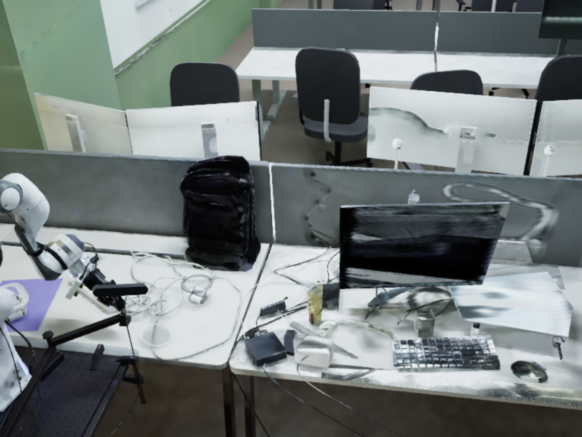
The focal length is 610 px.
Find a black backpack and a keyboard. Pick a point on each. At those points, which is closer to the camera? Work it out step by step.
Black backpack: at (215, 215), depth: about 258.4 cm
Keyboard: at (447, 353), depth: about 214.2 cm
Depths: 214.2 < 258.4
Answer: keyboard
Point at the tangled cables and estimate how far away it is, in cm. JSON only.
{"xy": [171, 262], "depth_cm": 266.2}
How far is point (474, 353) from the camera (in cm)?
215.0
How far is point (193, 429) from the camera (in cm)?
280.6
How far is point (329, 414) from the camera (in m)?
2.855
